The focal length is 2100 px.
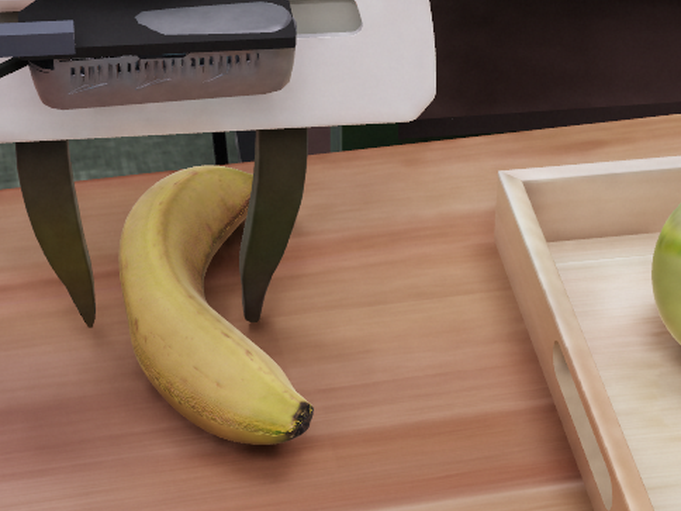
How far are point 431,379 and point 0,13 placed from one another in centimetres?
22.0

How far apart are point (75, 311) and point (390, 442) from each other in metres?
0.15

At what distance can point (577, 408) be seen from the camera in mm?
780

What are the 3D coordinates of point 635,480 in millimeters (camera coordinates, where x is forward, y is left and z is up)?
(714, -101, -77)

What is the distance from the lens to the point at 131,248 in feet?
2.70

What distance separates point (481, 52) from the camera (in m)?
1.17

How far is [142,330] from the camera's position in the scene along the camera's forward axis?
0.80 metres

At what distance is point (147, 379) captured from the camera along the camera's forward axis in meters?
0.81

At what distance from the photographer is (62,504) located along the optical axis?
0.76 m

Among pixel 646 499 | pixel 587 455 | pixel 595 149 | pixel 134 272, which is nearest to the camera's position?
pixel 646 499

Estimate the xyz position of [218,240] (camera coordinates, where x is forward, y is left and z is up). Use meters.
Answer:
(0.860, 0.050, 0.006)

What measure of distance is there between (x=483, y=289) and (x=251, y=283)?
0.340 feet

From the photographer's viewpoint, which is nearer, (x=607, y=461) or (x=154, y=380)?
(x=607, y=461)

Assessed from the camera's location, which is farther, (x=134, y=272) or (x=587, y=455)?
(x=134, y=272)

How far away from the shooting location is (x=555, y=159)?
941 millimetres

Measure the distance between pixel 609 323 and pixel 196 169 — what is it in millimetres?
181

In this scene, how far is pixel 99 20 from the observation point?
693mm
